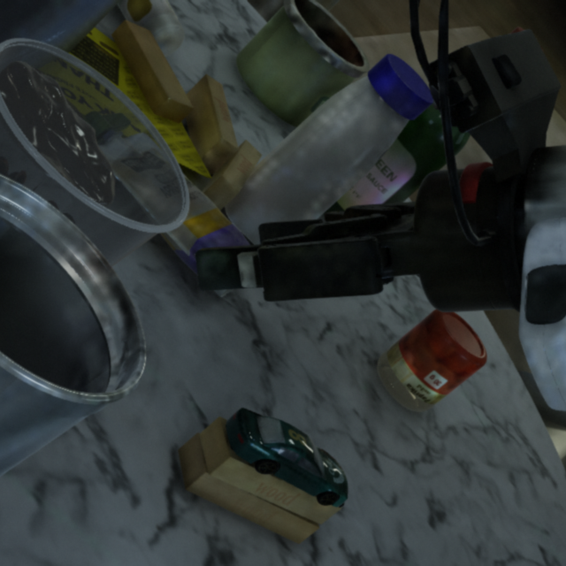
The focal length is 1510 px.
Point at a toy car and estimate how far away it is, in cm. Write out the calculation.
Position in the image: (293, 451)
Endpoints: (277, 477), (301, 431)
Size in pixels = √((301 − 277)² + (477 − 431)²) = 52 px
Actual size ≈ 2.4 cm
Depth = focal length × actual size / size in pixels = 1510 × 2.4 / 52 = 69.7 cm
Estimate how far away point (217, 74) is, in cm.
108.9
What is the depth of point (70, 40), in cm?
87.9
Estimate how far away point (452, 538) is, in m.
0.85
